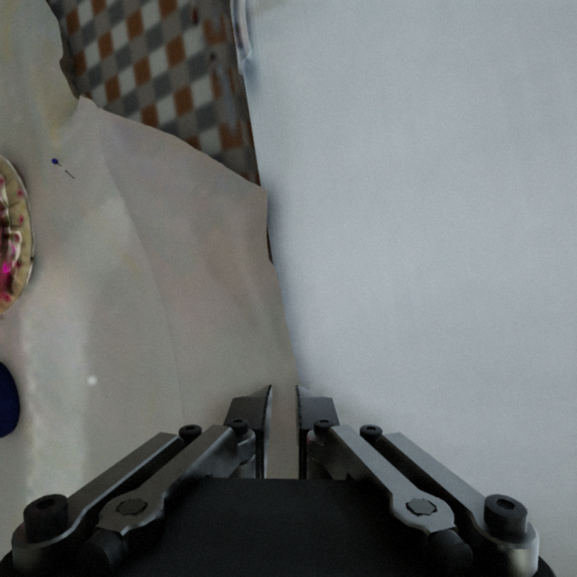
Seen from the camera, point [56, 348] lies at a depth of two hundred ninety-seven millimetres.
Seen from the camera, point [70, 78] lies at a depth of two hundred eighty-eight millimetres.
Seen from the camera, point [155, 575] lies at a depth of sixty-four millimetres.
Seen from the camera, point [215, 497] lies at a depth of eighty-four millimetres.
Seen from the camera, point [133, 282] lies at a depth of two hundred fifty-eight millimetres.
